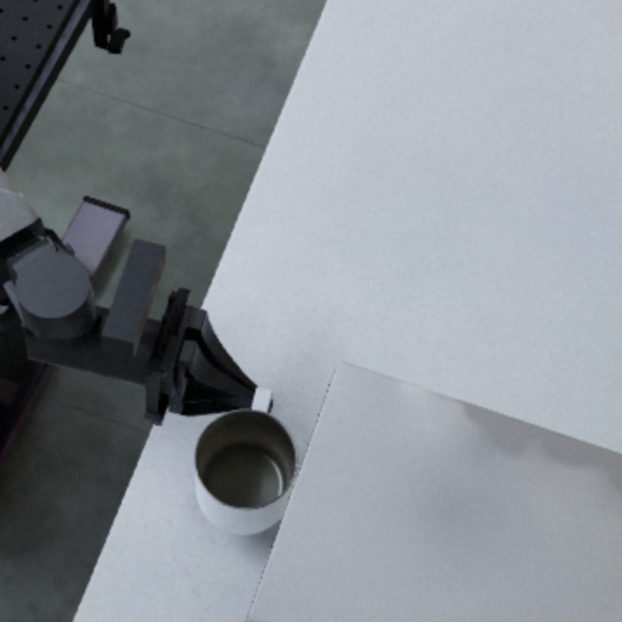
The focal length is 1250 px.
[request] Need depth of the white mug at (245, 489) from the camera. Tell me briefly.
[reply] Maybe 1077 millimeters.
[request] Give me the range from the camera to the surface at (529, 185). Answer in a sentence.
[reply] I'd say 1303 millimeters.
[request] Which one is closer to the lens, the surface at (186, 308) or the surface at (400, 280), in this image? Answer in a sentence.
[reply] The closer one is the surface at (186, 308).
[request] Which is nearer in depth, the surface at (176, 351) or the surface at (155, 4)? Answer in a sentence.
[reply] The surface at (176, 351) is closer.
[request] Is the surface at (52, 261) or is the surface at (207, 58) the farther one from the camera? Tell me briefly.
[reply] Looks like the surface at (207, 58).
[request] Not the pixel distance, the real one: how far is the surface at (155, 4) from the surface at (400, 280)? Answer in a sentence.
[reply] The distance is about 1358 millimeters.
[request] how far between the surface at (52, 261) and the white mug at (245, 489)
Answer in a sentence.
[reply] It comes to 264 millimeters.
